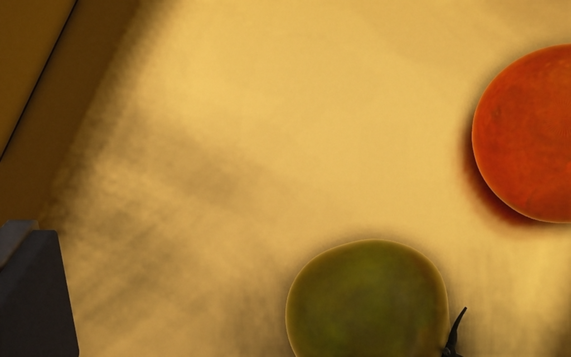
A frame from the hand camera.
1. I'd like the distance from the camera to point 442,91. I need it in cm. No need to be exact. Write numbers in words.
Sixteen centimetres
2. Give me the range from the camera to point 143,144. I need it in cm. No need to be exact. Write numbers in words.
Seventeen centimetres
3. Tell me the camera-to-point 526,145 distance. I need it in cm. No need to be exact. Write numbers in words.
Thirteen centimetres
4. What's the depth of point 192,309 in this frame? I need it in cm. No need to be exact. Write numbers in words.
Sixteen centimetres
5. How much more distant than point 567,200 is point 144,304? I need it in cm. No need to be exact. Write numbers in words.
Three centimetres
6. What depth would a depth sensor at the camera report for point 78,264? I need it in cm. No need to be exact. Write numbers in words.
Seventeen centimetres
